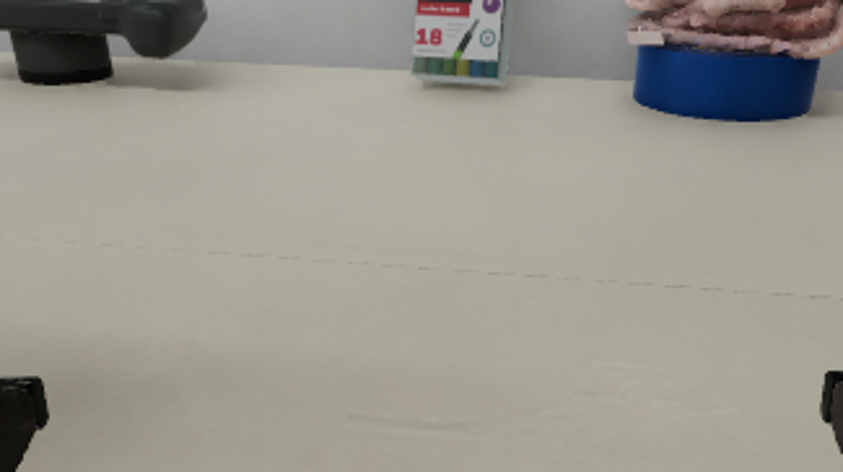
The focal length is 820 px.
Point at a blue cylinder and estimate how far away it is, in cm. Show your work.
Location: (670, 92)
Endpoints: (635, 78), (814, 91)
Apparent size = sqrt((814 - 635)^2 + (91 - 78)^2) = 179 px
Physical size ≈ 11.5 cm
Depth = focal length * physical size / apparent size = 820 * 11.5 / 179 = 52.7 cm
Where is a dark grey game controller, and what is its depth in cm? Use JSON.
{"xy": [162, 35], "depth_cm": 54.8}
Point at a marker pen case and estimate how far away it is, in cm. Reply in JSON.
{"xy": [450, 29], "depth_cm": 58.2}
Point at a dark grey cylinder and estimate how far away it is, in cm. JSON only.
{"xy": [73, 60], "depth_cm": 58.8}
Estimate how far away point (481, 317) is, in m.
0.271
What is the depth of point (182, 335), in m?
0.257
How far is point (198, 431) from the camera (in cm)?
21.1
